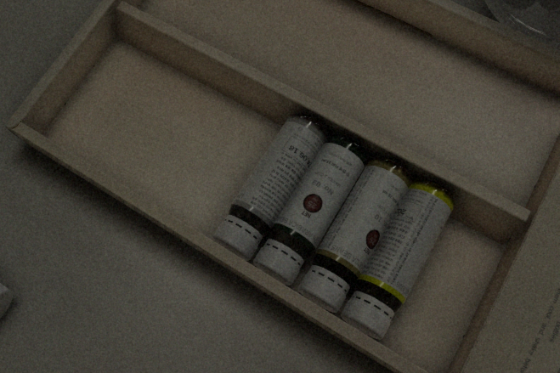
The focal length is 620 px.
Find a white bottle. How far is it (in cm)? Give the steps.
Location: (358, 225)
Edges: (332, 272), (397, 161)
Apparent size = sqrt((397 - 332)^2 + (272 - 161)^2) = 129 px
Physical size: about 6.4 cm
Distance = focal length * physical size / apparent size = 620 * 6.4 / 129 = 30.8 cm
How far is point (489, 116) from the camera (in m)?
0.334
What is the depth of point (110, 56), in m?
0.362
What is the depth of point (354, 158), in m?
0.307
